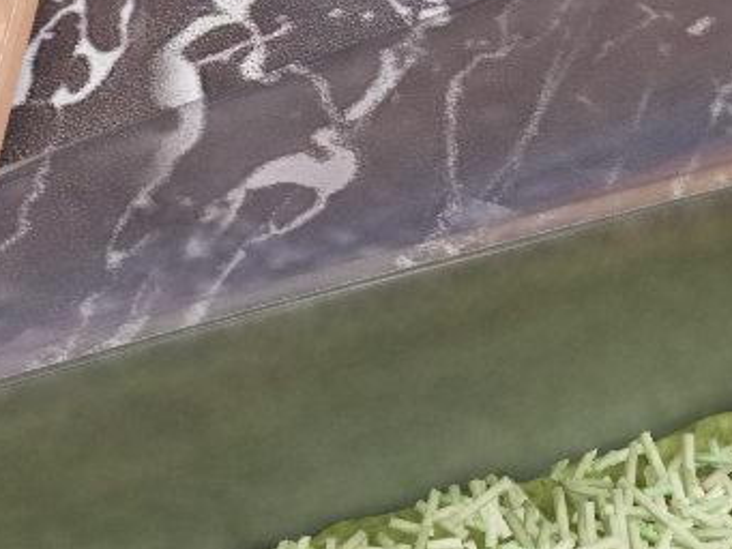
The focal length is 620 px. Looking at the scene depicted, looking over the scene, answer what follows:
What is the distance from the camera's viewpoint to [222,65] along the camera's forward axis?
0.177 metres

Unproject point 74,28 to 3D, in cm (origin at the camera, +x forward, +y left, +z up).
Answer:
(18.7, 7.5, 6.0)

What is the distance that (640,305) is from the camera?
69 mm

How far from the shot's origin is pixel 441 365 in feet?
0.220

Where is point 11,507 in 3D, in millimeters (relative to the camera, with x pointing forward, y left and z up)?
(62, 36, -25)

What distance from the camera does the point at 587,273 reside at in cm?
6.3

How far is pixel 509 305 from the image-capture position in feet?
0.208

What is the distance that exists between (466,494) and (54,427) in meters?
0.059

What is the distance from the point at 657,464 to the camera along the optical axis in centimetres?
9.1

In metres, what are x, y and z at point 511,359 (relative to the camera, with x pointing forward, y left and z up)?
(0.070, -0.017, -0.010)

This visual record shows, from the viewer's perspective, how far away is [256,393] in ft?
0.203

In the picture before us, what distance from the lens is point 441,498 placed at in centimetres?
8.8

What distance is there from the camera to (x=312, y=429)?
68 millimetres
